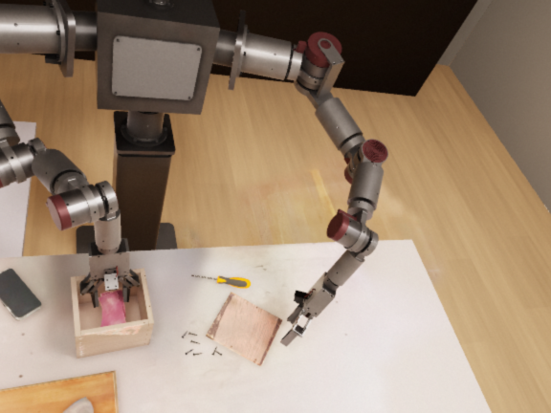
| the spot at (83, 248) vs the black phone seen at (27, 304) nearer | the black phone seen at (27, 304) |
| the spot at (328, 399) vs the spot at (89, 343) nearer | the spot at (89, 343) |
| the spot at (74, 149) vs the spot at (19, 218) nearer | the spot at (19, 218) |
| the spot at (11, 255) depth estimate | 1.32m |
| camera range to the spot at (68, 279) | 1.22m |
